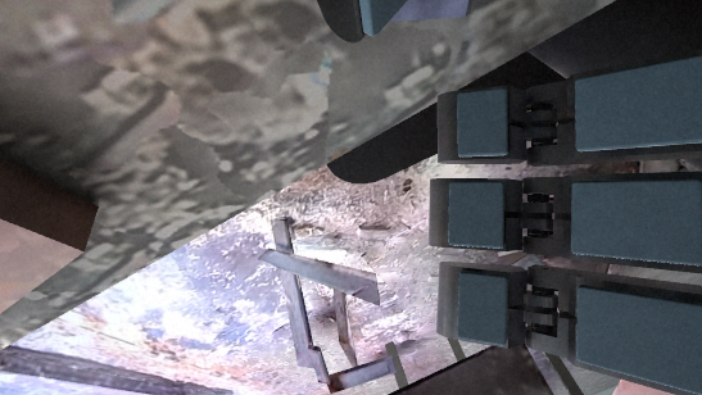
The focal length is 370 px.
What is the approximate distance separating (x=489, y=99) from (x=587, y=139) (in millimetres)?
31

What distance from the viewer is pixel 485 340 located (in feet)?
0.389

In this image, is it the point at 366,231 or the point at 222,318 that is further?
the point at 222,318

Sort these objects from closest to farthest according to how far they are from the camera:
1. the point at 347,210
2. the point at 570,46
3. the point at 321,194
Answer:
the point at 570,46, the point at 321,194, the point at 347,210

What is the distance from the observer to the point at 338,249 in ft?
4.734

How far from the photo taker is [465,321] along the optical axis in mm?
121

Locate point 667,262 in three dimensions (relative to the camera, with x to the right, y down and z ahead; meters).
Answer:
(0.084, 0.017, 0.095)

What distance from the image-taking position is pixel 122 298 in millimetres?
1323

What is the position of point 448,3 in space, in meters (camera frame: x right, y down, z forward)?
(0.033, -0.066, 0.123)

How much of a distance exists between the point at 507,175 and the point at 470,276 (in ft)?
4.565

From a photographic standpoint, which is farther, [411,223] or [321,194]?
[411,223]

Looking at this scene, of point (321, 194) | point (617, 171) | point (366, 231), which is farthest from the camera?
point (617, 171)

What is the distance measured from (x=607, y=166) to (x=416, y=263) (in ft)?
2.968

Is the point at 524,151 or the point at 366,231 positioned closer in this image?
the point at 524,151

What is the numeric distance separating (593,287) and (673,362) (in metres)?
0.024

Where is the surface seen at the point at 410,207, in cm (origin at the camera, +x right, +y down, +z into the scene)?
(22.3, 3.5, 137.6)

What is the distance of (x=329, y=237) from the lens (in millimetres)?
1380

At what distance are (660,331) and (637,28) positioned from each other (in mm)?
224

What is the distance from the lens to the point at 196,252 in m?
1.256

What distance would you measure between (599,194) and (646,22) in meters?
0.198

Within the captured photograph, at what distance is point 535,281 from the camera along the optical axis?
123 mm

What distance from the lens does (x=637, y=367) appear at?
0.097m

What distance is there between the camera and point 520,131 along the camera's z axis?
12.4cm
